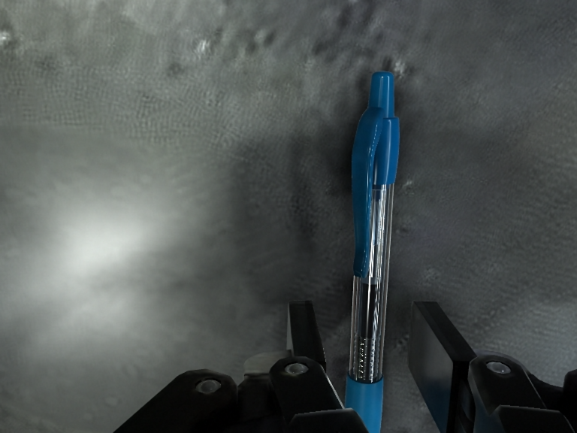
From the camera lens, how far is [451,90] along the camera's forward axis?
0.156 metres

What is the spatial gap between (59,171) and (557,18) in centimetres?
14.0

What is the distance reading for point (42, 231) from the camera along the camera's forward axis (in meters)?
0.162

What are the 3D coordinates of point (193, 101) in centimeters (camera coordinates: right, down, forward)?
(-2.6, -3.1, 15.4)

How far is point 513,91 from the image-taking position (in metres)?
0.157

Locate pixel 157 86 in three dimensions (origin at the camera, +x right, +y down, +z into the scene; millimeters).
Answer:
(-35, -35, 153)

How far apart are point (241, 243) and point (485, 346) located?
8.2 centimetres

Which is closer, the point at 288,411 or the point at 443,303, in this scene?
the point at 288,411

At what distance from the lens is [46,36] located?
148mm

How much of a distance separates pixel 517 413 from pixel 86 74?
5.05 inches

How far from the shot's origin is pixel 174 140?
157 mm

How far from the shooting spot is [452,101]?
15.7cm

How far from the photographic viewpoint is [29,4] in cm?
14.6

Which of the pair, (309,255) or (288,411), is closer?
(288,411)

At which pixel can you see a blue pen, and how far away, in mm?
(372, 195), 153 mm

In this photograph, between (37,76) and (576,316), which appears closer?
(37,76)

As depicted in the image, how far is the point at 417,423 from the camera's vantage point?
0.604 ft
